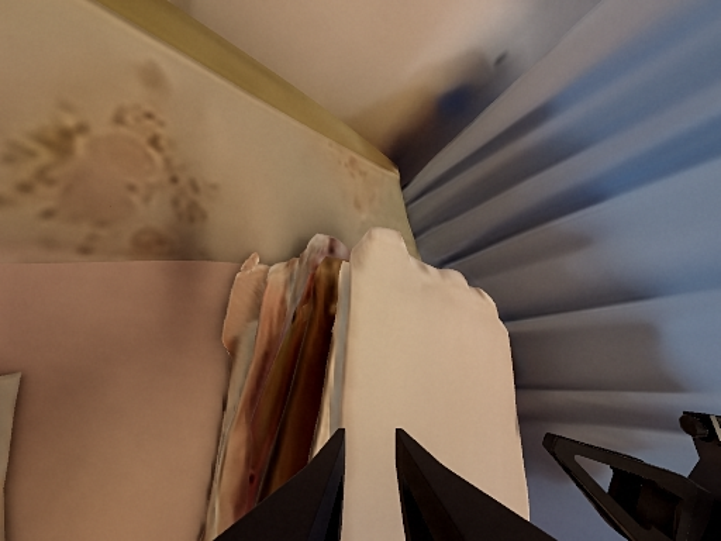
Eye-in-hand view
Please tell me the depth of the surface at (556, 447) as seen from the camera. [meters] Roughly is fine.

About 0.21m

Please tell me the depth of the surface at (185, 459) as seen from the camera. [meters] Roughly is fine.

About 0.17m

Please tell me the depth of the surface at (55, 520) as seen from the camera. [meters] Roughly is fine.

About 0.13m

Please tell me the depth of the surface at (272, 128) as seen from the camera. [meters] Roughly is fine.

About 0.35m

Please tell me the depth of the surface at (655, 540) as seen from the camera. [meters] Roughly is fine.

About 0.16m

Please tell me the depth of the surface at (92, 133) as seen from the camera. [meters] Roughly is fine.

About 0.20m

